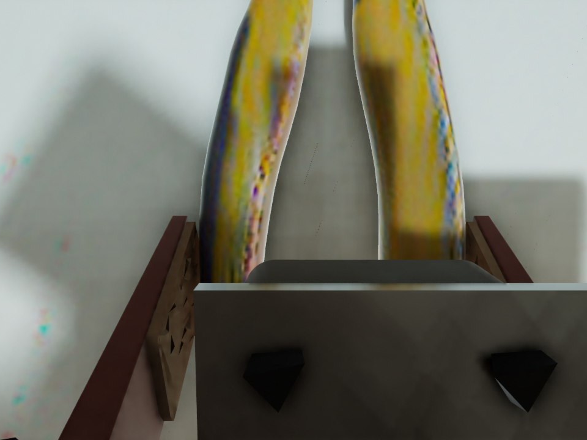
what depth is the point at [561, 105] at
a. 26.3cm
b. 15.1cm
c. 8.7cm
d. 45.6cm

b

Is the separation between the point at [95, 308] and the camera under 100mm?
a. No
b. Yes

a

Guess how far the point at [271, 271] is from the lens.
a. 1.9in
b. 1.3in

a

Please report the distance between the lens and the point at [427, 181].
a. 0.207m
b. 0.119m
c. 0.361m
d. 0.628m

b

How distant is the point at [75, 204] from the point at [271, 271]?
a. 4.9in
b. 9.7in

a

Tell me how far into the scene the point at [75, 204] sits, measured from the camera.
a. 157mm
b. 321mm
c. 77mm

a

